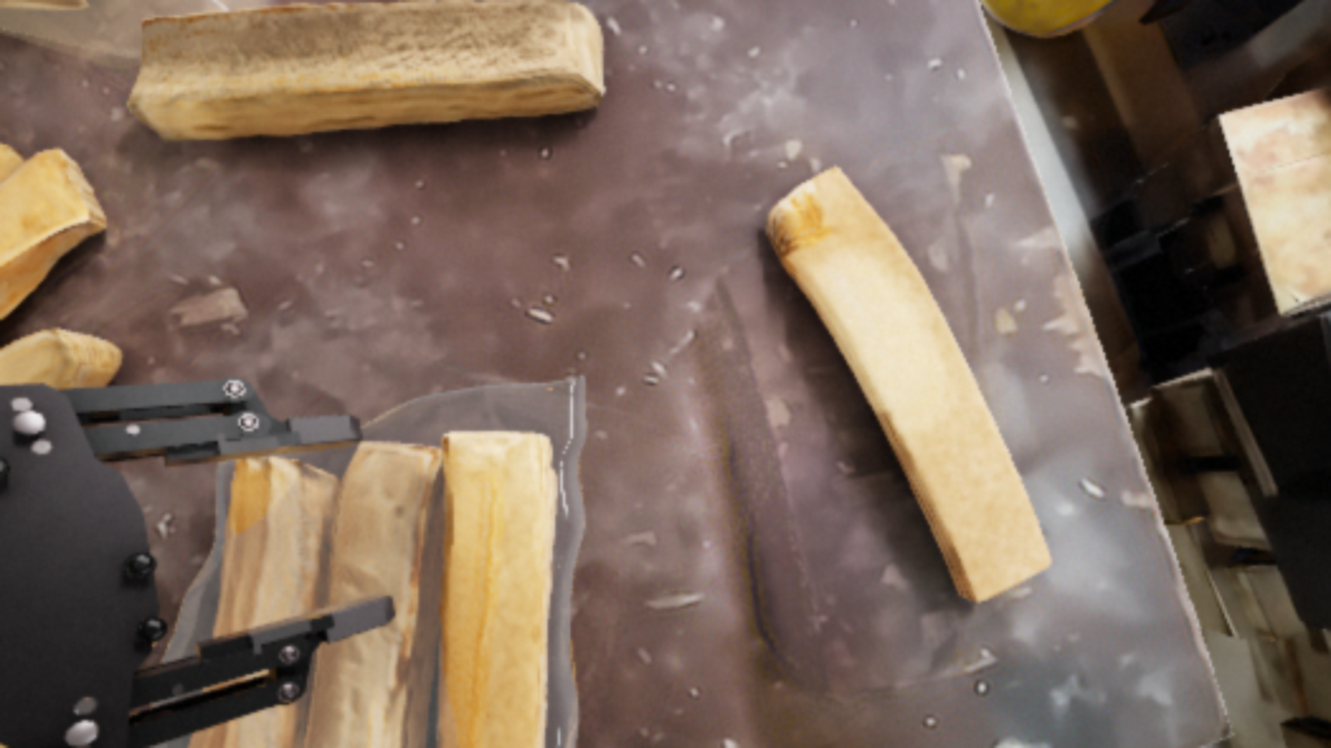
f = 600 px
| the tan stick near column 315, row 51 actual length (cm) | 18.7 |
